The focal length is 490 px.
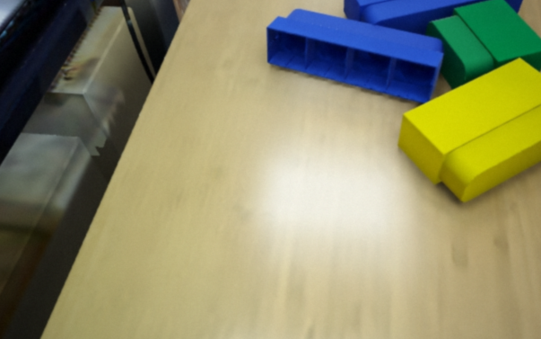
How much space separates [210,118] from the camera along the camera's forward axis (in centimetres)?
36.1

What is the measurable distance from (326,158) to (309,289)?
0.305 feet

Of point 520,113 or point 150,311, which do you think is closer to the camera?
point 150,311

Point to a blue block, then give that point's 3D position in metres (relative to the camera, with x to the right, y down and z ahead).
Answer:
[363,47], at (0.065, -0.085, 0.342)

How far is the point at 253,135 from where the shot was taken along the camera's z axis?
1.140ft

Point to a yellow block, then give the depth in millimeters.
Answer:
(504, 131), 291 millimeters

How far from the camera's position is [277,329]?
0.263 meters

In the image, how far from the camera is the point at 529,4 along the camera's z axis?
407 millimetres

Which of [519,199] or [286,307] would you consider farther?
[519,199]

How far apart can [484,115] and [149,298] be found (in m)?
0.225

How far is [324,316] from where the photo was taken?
0.265 m

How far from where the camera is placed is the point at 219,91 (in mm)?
378

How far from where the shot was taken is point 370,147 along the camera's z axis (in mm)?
332

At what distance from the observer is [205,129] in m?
0.355

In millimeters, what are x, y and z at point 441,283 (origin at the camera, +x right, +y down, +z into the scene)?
(94, 62, 270)

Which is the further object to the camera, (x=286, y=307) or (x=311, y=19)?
(x=311, y=19)

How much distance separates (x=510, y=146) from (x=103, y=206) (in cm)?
25.3

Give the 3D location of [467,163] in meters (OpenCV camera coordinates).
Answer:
(0.112, -0.004, 0.280)

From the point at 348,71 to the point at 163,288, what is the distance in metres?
0.203
